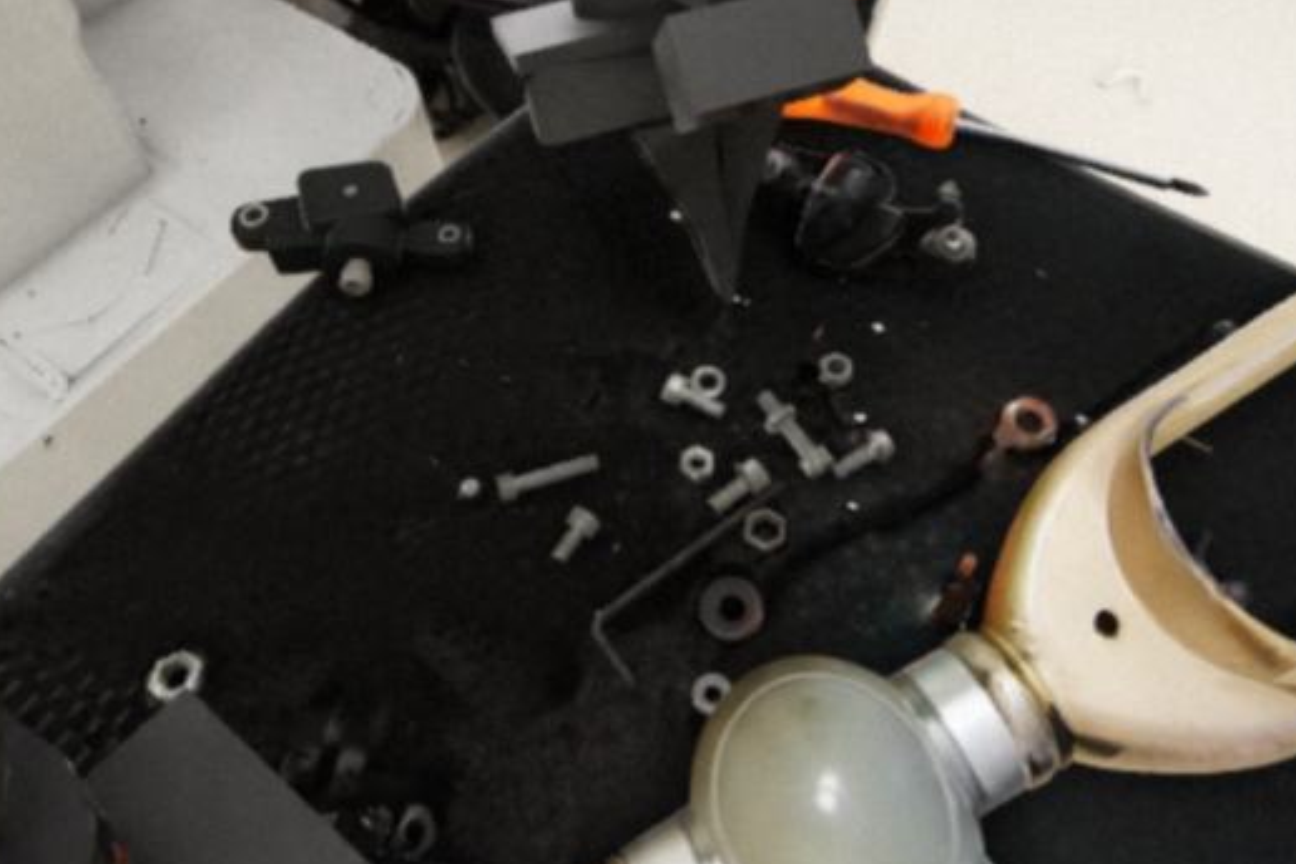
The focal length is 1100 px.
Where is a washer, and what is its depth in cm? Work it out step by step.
Location: (717, 624)
Endpoints: (698, 610), (763, 610)
Span in the image = 763 - 698 = 65 px
Actual span ~ 1.9 cm
Distance from the camera = focal length * actual span / span in the image = 1100 * 1.9 / 65 = 32.2 cm
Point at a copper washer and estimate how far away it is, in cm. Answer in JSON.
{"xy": [1008, 413], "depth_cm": 37.0}
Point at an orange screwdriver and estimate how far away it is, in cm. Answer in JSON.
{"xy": [872, 111], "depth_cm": 44.5}
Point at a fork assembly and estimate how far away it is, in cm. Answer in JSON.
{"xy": [1151, 669], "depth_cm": 27.7}
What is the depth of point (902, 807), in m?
0.257
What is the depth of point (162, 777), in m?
0.187
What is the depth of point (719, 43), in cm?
23.8
